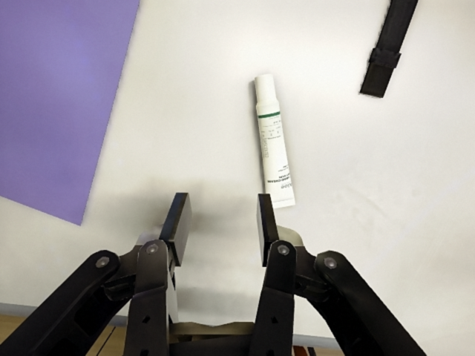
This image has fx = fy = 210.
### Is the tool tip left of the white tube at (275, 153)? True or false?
True.

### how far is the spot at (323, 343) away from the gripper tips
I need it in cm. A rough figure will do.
The spot at (323, 343) is 34cm away.

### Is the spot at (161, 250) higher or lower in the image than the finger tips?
In the image, the spot at (161, 250) appears lower than the finger tips.

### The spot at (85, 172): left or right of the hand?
It's left for the spot at (85, 172).

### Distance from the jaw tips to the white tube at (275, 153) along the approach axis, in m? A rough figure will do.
Around 0.09m to go.

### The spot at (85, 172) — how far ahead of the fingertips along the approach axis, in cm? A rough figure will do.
It's 10cm.

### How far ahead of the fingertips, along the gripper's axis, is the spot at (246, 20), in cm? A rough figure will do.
Something like 14cm.

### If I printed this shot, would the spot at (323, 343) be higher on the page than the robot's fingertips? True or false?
False.

